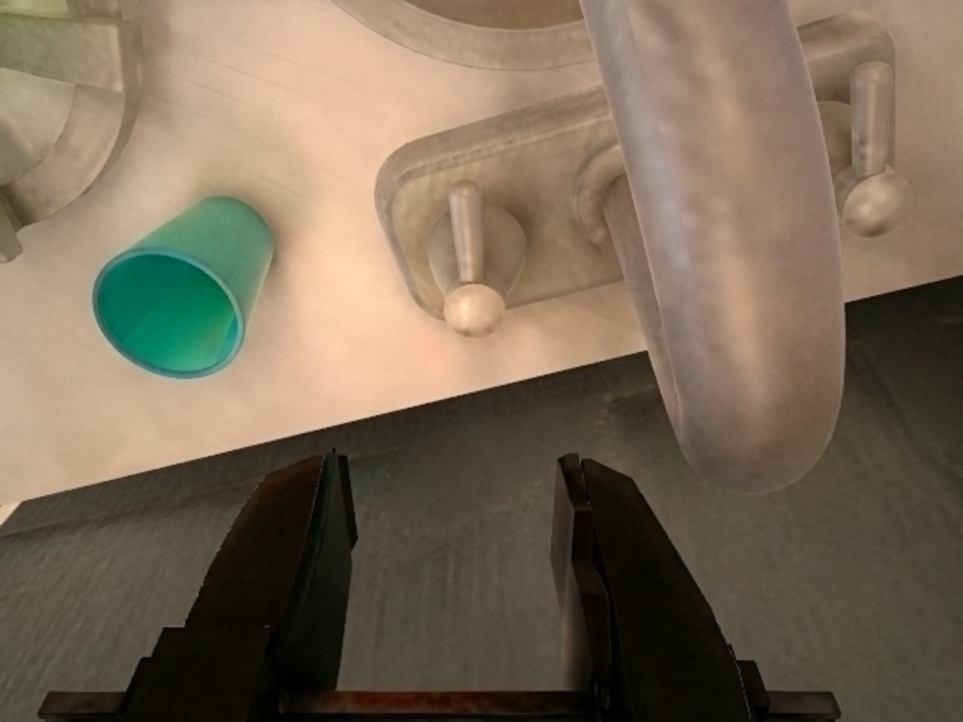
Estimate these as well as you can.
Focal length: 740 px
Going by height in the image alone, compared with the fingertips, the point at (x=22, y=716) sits lower.
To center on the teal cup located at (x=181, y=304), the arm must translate left.
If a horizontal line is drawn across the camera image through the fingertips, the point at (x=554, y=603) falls below it.
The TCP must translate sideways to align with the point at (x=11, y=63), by 0.12 meters to the left.
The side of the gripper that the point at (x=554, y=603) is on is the right.
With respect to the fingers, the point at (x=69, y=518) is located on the left.
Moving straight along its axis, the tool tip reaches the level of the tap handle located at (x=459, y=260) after 0.08 meters.
